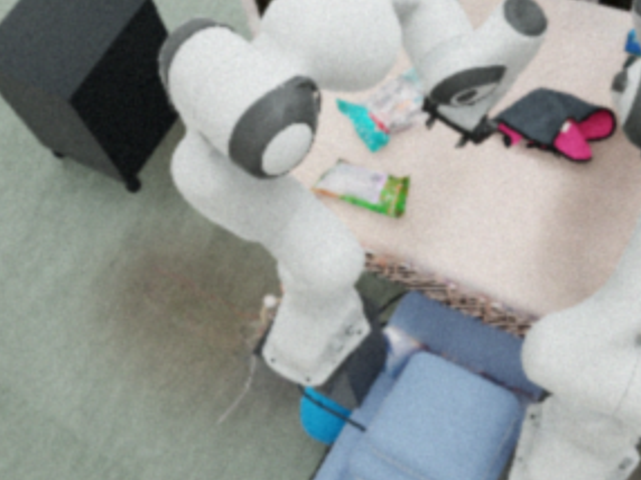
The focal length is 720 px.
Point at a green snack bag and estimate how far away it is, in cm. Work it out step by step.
Location: (377, 194)
Edges: (320, 176), (405, 197)
Size in pixels = sqrt((405 - 320)^2 + (197 - 176)^2) = 88 px
True size: about 18.6 cm
Distance from the camera = focal length * true size / size in pixels = 720 * 18.6 / 88 = 152.2 cm
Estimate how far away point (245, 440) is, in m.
2.092
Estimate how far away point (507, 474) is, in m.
1.210
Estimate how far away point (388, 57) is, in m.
0.845
